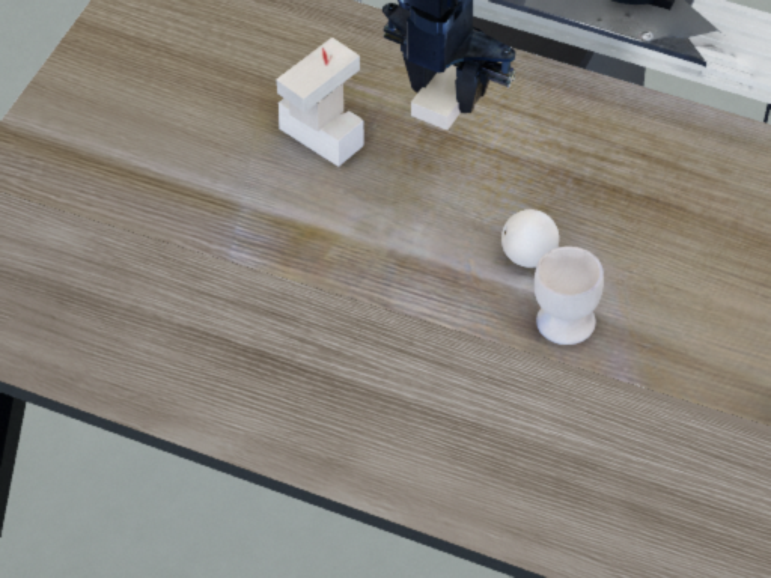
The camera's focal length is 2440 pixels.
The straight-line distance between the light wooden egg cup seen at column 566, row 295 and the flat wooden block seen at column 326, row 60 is 0.27 m.
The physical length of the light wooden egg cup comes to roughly 0.07 m.
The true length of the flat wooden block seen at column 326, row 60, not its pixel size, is 0.06 m.
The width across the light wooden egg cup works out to 0.05 m.
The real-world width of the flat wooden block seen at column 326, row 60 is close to 0.03 m.
